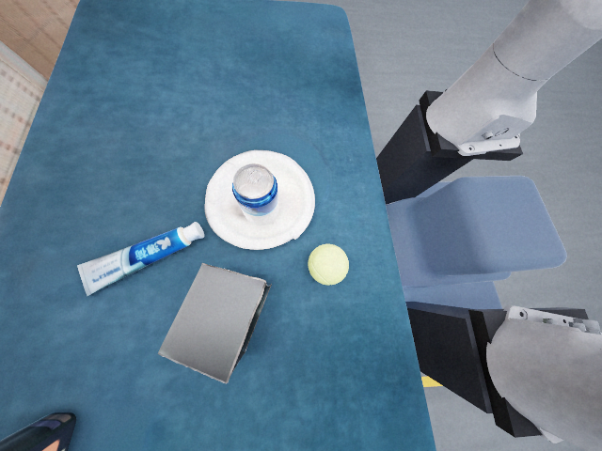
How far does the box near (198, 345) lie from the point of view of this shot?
Its depth is about 0.222 m.

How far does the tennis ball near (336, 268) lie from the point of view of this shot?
Its depth is about 0.293 m.

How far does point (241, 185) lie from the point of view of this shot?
Its depth is about 0.269 m.

